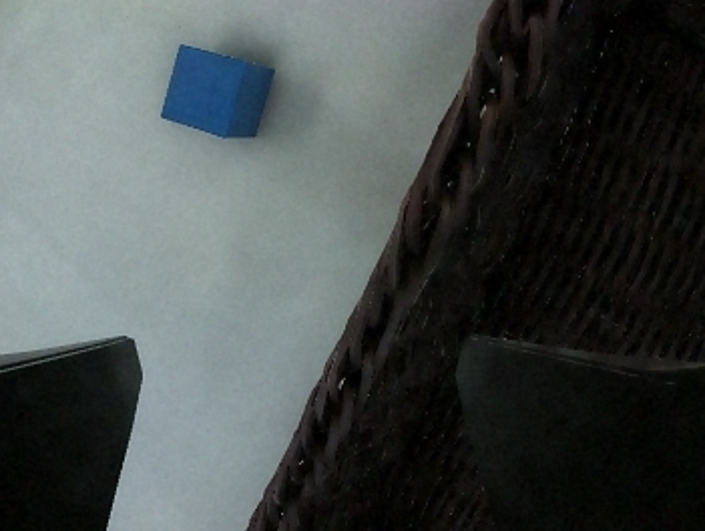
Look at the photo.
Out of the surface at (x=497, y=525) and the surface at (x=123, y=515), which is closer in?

The surface at (x=497, y=525)

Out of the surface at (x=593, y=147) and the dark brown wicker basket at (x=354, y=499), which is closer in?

The surface at (x=593, y=147)

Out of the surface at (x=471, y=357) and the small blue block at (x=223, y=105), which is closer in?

The surface at (x=471, y=357)

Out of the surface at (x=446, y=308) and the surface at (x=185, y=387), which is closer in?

The surface at (x=446, y=308)

